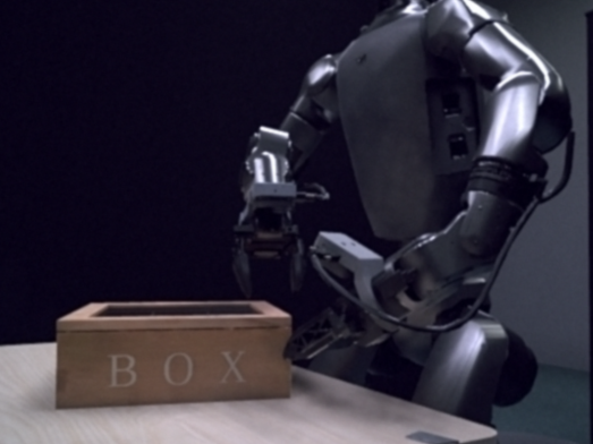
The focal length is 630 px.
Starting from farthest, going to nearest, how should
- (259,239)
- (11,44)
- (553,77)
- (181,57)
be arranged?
(181,57)
(11,44)
(259,239)
(553,77)

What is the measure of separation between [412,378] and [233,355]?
6.628ft

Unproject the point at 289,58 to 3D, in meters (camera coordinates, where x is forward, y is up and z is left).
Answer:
(2.334, 0.600, 0.023)

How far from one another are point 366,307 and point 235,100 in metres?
1.776

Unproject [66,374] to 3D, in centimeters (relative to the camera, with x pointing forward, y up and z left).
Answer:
(62.5, -14.8, 22.2)

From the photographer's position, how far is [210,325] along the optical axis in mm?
650

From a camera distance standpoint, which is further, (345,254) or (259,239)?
(259,239)

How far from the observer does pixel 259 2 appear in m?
2.285

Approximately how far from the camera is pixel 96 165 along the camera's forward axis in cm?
191.5

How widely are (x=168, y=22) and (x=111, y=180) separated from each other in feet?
1.808

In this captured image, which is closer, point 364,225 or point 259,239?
point 259,239

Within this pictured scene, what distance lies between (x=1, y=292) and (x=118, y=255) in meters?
0.325

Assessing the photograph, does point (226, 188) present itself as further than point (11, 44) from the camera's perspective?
Yes

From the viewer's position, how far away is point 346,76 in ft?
2.880

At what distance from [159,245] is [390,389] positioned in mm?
1103

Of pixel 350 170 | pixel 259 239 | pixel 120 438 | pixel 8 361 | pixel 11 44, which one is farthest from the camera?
pixel 350 170

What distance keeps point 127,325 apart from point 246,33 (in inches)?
70.24

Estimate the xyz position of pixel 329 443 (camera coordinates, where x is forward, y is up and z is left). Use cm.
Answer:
(49.8, -17.6, -2.6)

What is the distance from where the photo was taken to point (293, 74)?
2.336 m

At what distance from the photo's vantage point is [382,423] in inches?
21.95

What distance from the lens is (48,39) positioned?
6.112ft

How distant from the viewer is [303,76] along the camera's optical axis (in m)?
2.355

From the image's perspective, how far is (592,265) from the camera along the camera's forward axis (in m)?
2.041
